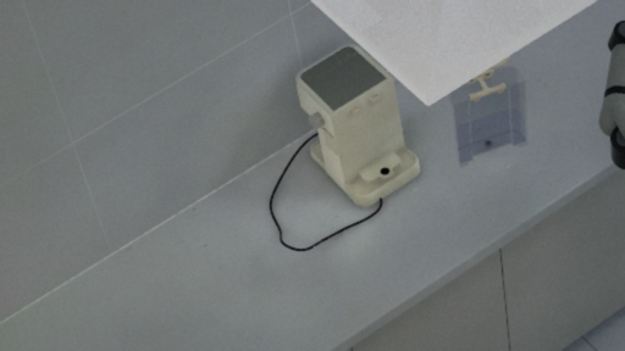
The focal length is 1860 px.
- depth of the cream drink machine at 363,160
Report lengths in m. Return JSON.
- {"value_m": 4.49}
- Guess how far the spot at 501,261 is from the lens. Report lengths in m. Return JSON.
- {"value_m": 4.57}
- Say the depth of the spot at 404,160. Report lengths in m. Return JSON.
- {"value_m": 4.52}
- What's the distance to the spot at 15,102 from the camera position (m)? Return JSON.
- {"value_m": 4.02}
- The spot at 479,300 is less than 2m from camera, true? Return JSON.
- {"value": false}
- How far is the spot at 404,160 from the cream drink machine at 363,160 (m)? Return JSON.
- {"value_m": 0.11}
